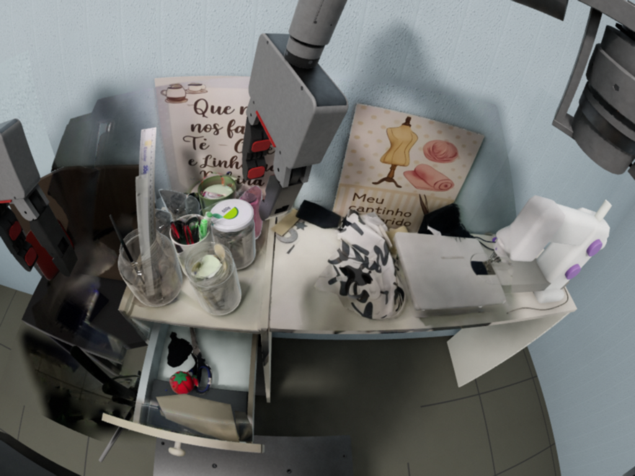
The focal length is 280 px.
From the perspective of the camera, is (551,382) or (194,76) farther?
(551,382)

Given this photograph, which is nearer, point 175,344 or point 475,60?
point 475,60

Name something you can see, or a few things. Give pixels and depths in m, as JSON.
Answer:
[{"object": "clear jar", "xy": [219, 298], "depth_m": 0.436}, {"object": "white ruler", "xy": [144, 157], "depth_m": 0.405}, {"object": "white extension table", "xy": [425, 276], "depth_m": 0.525}, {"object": "white sewing machine", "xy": [555, 260], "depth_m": 0.542}, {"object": "patterned fabric", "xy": [362, 273], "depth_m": 0.581}, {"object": "sewing poster board", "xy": [409, 147], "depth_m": 0.538}]

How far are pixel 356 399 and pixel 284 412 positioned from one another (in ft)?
1.01

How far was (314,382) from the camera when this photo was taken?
3.542ft

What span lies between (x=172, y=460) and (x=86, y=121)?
0.85m

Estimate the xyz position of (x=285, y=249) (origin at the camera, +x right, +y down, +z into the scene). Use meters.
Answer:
(-0.069, 0.025, 0.600)

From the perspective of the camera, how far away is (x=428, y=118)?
50.0 cm

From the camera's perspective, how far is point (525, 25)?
12.82 inches

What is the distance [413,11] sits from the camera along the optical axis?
1.144 ft

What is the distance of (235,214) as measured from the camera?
1.616 feet

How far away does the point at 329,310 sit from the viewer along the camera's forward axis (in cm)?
51.1

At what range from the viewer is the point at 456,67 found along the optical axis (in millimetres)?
418

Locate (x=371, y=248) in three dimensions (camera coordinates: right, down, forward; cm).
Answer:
(11.9, 2.3, 61.1)

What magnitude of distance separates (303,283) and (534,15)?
0.74 m

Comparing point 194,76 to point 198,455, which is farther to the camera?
point 198,455

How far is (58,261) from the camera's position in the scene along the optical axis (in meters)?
0.34

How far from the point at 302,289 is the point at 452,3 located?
615 mm
